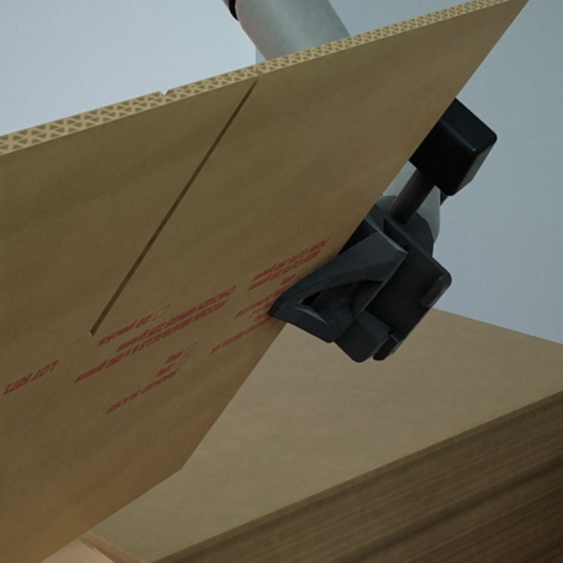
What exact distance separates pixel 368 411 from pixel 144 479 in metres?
0.838

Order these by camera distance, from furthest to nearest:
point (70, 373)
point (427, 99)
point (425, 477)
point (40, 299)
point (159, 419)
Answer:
point (425, 477), point (159, 419), point (427, 99), point (70, 373), point (40, 299)

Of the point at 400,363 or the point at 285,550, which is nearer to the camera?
the point at 285,550

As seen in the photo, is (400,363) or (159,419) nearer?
(159,419)

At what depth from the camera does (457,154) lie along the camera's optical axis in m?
0.758

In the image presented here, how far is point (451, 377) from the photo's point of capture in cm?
172.1

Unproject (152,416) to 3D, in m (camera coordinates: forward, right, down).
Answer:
(0.710, -0.063, 0.066)

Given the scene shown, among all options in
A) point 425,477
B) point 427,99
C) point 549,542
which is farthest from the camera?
point 549,542

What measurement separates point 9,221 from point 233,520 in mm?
988

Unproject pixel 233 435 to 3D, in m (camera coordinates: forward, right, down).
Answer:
(1.559, -0.052, 0.166)

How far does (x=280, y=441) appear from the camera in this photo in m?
1.542

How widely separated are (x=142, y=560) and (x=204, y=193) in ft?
2.718

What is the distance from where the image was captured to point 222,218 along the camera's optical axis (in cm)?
55.7

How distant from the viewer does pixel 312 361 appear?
5.854ft

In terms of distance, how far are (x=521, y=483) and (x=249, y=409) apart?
324mm

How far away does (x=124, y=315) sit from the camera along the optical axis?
554 millimetres

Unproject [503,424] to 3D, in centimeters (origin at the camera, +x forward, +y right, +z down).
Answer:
(161.0, 24.6, 15.8)

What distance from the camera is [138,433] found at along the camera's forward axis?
71.5 centimetres

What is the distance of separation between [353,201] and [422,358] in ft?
3.623

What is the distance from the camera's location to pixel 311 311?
2.550ft

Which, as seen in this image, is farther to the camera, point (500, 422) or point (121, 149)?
point (500, 422)

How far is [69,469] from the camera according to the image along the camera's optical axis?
663 millimetres

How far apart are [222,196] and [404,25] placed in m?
0.100
